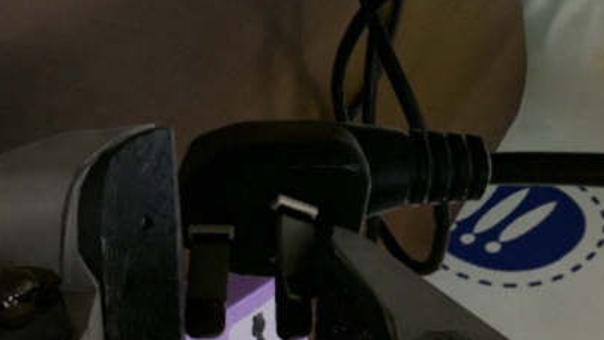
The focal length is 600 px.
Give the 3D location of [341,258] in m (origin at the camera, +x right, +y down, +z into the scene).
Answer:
(0.006, 0.012, 0.087)

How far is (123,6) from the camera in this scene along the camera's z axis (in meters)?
0.205

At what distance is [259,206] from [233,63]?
162 millimetres

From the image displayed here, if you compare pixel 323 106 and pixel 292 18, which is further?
pixel 323 106

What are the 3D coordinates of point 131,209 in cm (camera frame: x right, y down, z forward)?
(-2.1, 0.5, 7.2)

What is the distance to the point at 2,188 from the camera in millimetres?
61

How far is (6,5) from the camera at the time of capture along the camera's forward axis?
0.173 metres

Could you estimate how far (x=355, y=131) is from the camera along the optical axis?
0.112 m

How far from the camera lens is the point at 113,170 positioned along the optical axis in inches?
2.63

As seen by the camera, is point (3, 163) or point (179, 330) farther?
point (179, 330)

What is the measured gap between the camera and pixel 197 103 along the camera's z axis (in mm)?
240

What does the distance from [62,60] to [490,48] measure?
0.369 m

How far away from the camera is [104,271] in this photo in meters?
0.061

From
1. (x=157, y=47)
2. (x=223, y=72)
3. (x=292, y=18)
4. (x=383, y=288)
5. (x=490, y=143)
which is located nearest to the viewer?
(x=383, y=288)

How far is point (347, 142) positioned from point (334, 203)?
0.035ft

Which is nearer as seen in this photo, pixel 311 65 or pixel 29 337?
pixel 29 337

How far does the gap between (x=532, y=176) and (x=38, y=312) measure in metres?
0.092

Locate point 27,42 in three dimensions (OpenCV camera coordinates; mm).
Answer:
(-84, -39, 180)

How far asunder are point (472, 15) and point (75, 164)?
0.420m

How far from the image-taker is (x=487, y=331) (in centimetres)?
7.4

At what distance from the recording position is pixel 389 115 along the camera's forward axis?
367 mm

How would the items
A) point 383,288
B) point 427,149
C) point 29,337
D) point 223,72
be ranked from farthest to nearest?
1. point 223,72
2. point 427,149
3. point 383,288
4. point 29,337

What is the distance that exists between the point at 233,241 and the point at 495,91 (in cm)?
43.1
